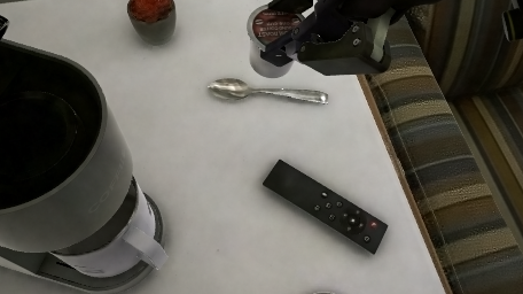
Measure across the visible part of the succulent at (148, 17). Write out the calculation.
Real size: about 5.8 cm
Endpoints: (130, 22), (175, 11)
Apparent size = sqrt((175 - 130)^2 + (22 - 11)^2) = 46 px
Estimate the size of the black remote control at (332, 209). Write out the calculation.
Real size: about 15.1 cm
Endpoints: (270, 171), (381, 240)
Apparent size = sqrt((381 - 270)^2 + (240 - 171)^2) = 131 px
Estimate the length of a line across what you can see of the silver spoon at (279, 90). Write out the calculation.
Real size: about 15.9 cm
Endpoints: (208, 87), (326, 93)
Apparent size = sqrt((326 - 208)^2 + (93 - 87)^2) = 118 px
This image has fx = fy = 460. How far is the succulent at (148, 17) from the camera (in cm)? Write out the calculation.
Depth = focal length * real size / apparent size = 460 * 5.8 / 46 = 58.0 cm
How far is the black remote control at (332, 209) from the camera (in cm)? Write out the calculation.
Depth = focal length * real size / apparent size = 460 * 15.1 / 131 = 53.0 cm
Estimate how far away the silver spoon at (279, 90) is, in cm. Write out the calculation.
Depth = focal length * real size / apparent size = 460 * 15.9 / 118 = 62.0 cm
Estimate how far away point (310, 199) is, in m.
0.54
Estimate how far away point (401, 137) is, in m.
0.68
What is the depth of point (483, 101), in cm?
96.1
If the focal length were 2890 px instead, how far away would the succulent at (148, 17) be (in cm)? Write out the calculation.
Depth = focal length * real size / apparent size = 2890 * 5.8 / 46 = 364.4 cm
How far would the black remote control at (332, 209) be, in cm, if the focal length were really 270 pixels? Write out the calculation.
Depth = focal length * real size / apparent size = 270 * 15.1 / 131 = 31.1 cm
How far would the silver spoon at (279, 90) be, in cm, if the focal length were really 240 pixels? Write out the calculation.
Depth = focal length * real size / apparent size = 240 * 15.9 / 118 = 32.3 cm
